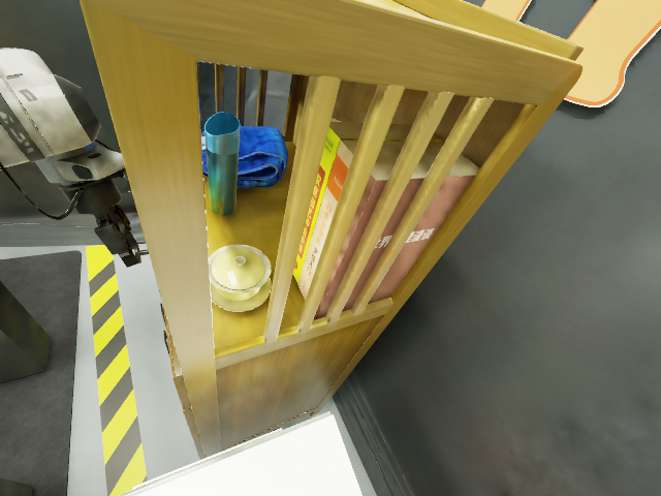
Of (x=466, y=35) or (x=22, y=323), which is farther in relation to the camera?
(x=22, y=323)

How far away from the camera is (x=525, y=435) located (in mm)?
679

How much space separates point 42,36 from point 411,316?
151.1 cm

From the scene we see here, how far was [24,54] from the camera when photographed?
400mm

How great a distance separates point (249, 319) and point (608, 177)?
0.67 m

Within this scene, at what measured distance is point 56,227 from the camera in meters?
1.35

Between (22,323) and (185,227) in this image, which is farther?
(22,323)

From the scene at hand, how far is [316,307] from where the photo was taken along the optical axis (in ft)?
1.39

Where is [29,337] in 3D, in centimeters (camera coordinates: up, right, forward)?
(-28.2, -95.1, 92.2)

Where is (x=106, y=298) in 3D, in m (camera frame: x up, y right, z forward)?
(-0.210, -0.939, 1.227)

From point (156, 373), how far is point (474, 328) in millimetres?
1101

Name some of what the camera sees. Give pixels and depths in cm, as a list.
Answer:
- teal bottle (221, 179): 55.9 cm
- lidded teacup (234, 295): 44.6 cm

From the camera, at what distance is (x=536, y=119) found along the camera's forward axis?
31.7cm

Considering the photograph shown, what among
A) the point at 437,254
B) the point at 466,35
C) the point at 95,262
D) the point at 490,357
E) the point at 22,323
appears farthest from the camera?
the point at 95,262

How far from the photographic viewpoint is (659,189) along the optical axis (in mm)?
464

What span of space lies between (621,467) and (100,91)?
71.56 inches

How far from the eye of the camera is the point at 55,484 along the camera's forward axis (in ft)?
2.71

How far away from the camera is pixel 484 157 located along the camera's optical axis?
1.280ft
